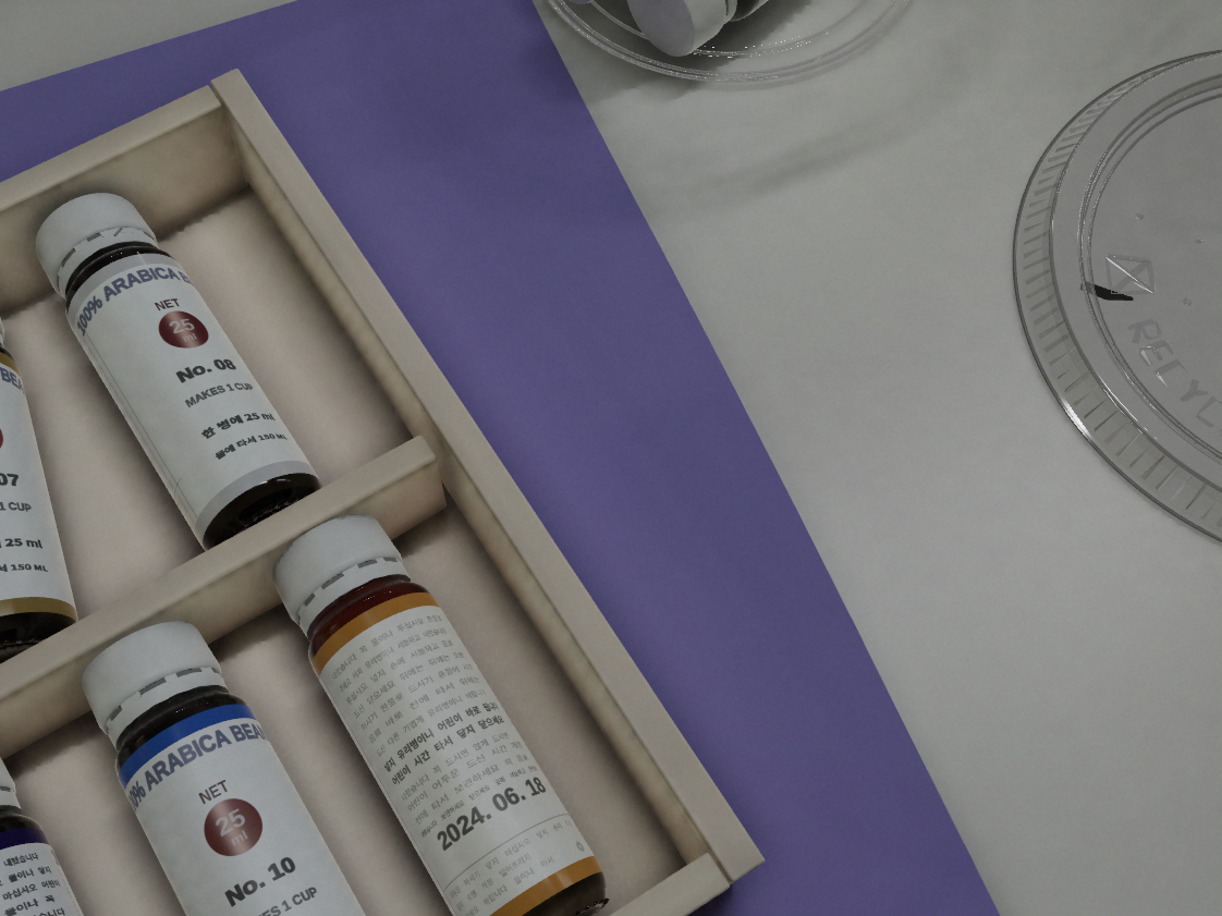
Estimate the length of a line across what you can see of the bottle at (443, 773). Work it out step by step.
Real size: about 2.4 cm
Opposite edges: (391, 805), (516, 729)
Size in the image = sqrt((516 - 391)^2 + (805 - 729)^2) = 146 px
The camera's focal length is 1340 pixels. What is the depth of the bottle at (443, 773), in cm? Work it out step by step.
Depth = focal length * real size / size in the image = 1340 * 2.4 / 146 = 22.0 cm
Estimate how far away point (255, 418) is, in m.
0.239
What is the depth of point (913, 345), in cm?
27.0
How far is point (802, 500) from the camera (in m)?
0.258
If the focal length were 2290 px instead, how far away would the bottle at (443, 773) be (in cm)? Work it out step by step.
Depth = focal length * real size / size in the image = 2290 * 2.4 / 146 = 37.6 cm
